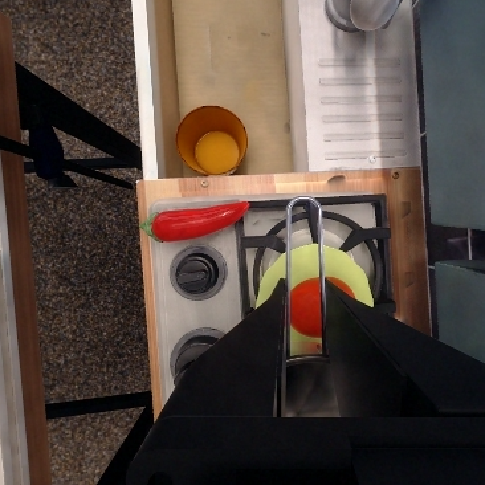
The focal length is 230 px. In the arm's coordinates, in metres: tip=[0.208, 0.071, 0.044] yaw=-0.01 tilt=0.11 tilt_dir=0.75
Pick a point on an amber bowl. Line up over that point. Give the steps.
Amber bowl: at (204, 131)
Spot straight below the gripper: (287, 267)
Offset right in the image ≈ -0.092 m
Offset up in the image ≈ 0.157 m
Image right, in the arm's axes = (cos(yaw), sin(yaw)) = (cos(-0.01), sin(-0.01)) = (1.000, -0.010)
Image up, in the arm's axes = (-sin(yaw), cos(yaw)) = (0.010, 1.000)
Move = offset right × image right + offset up × image up = -0.092 × (1.000, -0.010) + 0.157 × (0.010, 1.000) = (-0.090, 0.158) m
Target = tip + move = (0.208, 0.071) + (-0.090, 0.158) = (0.118, 0.229) m
Length of the move = √((-0.090)² + 0.158²) = 0.182 m
Lined up before the move (within 0.02 m)? 0.182 ≥ 0.02, so no
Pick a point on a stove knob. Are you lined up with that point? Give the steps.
Stove knob: at (188, 273)
Spot straight below the gripper: (287, 267)
Offset right in the image ≈ -0.078 m
Offset up in the image ≈ -0.005 m
Image right, in the arm's axes = (cos(yaw), sin(yaw)) = (cos(-0.01), sin(-0.01)) = (1.000, -0.010)
Image up, in the arm's axes = (-sin(yaw), cos(yaw)) = (0.010, 1.000)
Move = offset right × image right + offset up × image up = -0.078 × (1.000, -0.010) + (-0.005) × (0.010, 1.000) = (-0.078, -0.004) m
Target = tip + move = (0.208, 0.071) + (-0.078, -0.004) = (0.130, 0.067) m
Length of the move = √((-0.078)² + (-0.004)²) = 0.078 m
Lined up (within 0.02 m)? 0.078 ≥ 0.02, so no
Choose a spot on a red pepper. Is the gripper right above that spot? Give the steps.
Red pepper: at (157, 224)
Spot straight below the gripper: (287, 267)
Offset right in the image ≈ -0.101 m
Offset up in the image ≈ 0.034 m
Image right, in the arm's axes = (cos(yaw), sin(yaw)) = (cos(-0.01), sin(-0.01)) = (1.000, -0.010)
Image up, in the arm's axes = (-sin(yaw), cos(yaw)) = (0.010, 1.000)
Move = offset right × image right + offset up × image up = -0.101 × (1.000, -0.010) + 0.034 × (0.010, 1.000) = (-0.101, 0.035) m
Target = tip + move = (0.208, 0.071) + (-0.101, 0.035) = (0.107, 0.106) m
Length of the move = √((-0.101)² + 0.035²) = 0.107 m
Lined up (within 0.02 m)? 0.107 ≥ 0.02, so no
